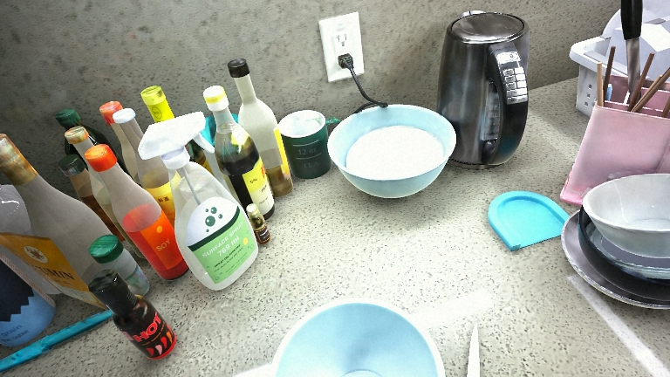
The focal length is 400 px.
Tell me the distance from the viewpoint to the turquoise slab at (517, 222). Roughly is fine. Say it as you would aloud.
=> sixty-four centimetres
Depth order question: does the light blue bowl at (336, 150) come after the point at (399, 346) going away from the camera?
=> yep
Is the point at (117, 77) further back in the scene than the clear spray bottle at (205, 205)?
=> yep
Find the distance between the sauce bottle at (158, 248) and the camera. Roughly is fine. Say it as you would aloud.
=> sixty centimetres
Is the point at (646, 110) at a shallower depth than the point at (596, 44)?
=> yep
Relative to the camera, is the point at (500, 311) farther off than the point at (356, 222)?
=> nope
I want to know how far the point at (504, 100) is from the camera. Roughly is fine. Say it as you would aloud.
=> fifty-eight centimetres
